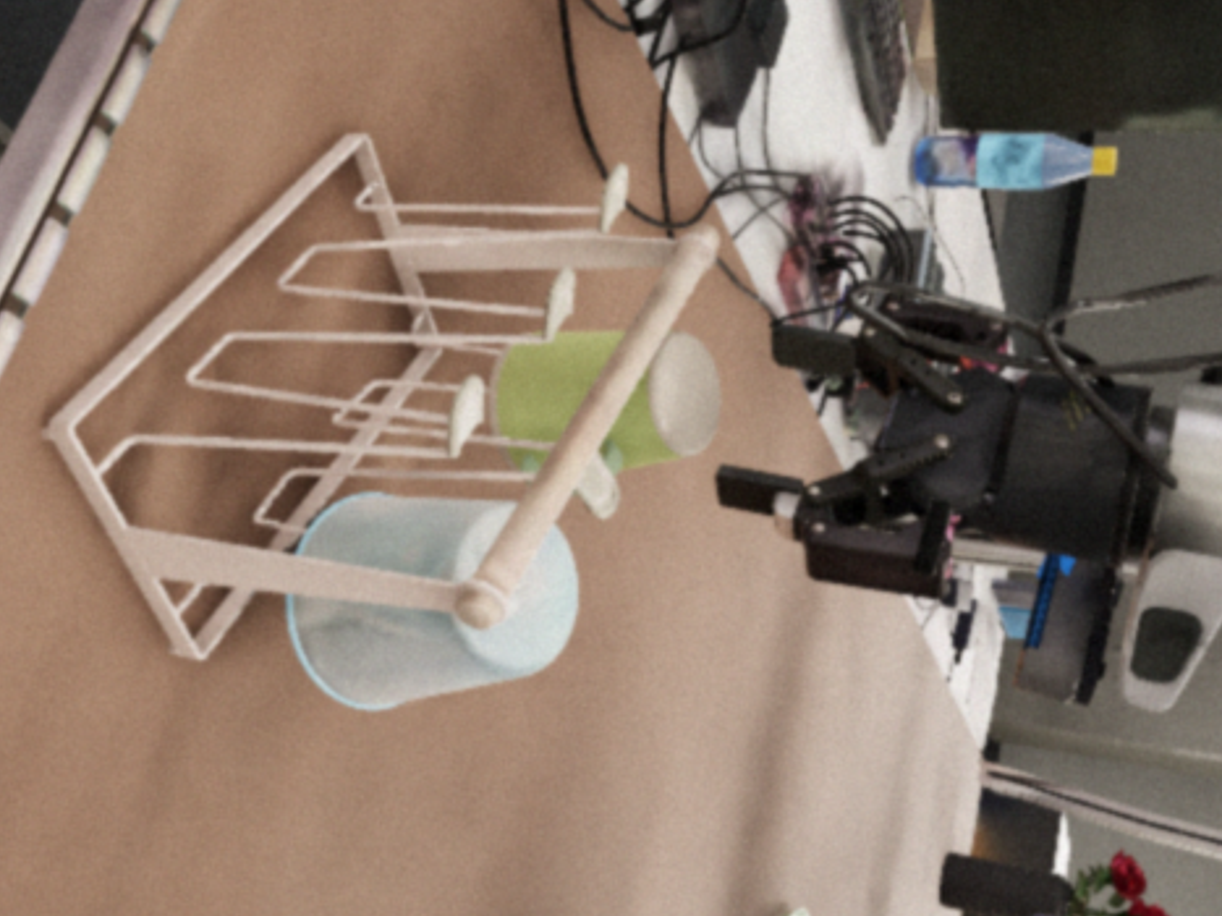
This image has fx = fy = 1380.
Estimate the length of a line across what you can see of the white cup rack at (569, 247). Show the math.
Real size ≈ 26.4 cm
Edges: (165, 627), (627, 181)
Size in the image = √((627 - 165)² + (627 - 181)²) = 642 px
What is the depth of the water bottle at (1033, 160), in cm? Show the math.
Real size ≈ 23.3 cm
Edges: (915, 160), (1114, 160)
Size in the image = 1114 - 915 = 199 px
Distance from the camera = focal length × real size / size in the image = 1380 × 23.3 / 199 = 161.6 cm
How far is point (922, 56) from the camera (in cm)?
167.2
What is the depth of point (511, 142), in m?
0.807
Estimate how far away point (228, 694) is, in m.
0.620
